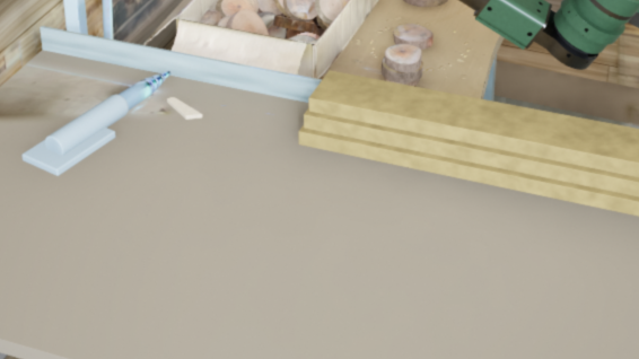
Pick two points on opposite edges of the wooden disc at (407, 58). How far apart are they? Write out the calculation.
Real size ≈ 6.1 cm
Opposite edges: (385, 58), (421, 58)
Size in the image = 421 - 385 = 36 px
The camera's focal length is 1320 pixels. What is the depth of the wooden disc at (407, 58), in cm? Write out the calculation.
Depth = focal length * real size / size in the image = 1320 * 6.1 / 36 = 223.7 cm
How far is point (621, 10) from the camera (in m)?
1.789
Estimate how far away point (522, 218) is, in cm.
171.0
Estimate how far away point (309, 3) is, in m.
2.388
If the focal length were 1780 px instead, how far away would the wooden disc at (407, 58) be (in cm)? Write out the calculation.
Depth = focal length * real size / size in the image = 1780 * 6.1 / 36 = 301.6 cm
